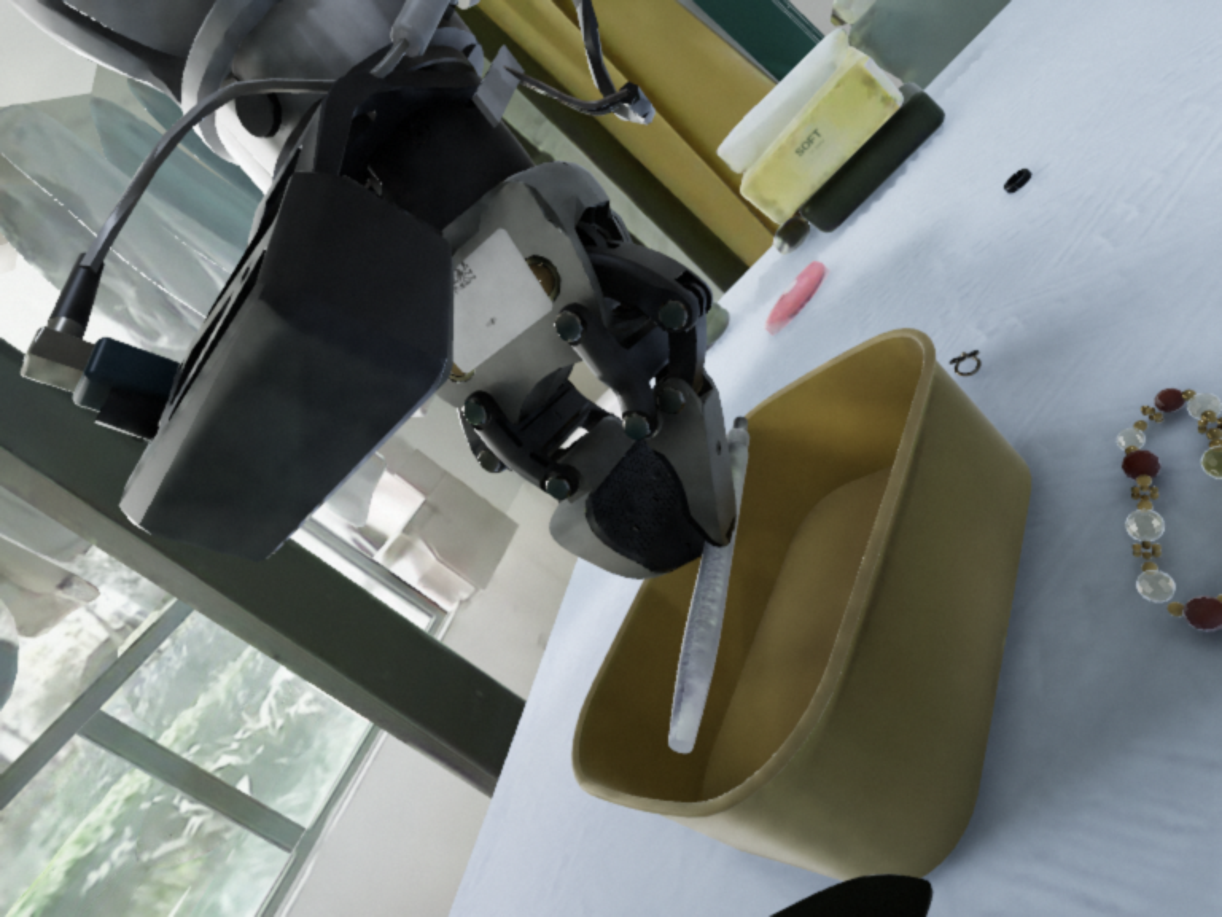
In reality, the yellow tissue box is 84 millimetres wide.
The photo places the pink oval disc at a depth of 512 millimetres.
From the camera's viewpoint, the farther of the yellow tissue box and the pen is the yellow tissue box.
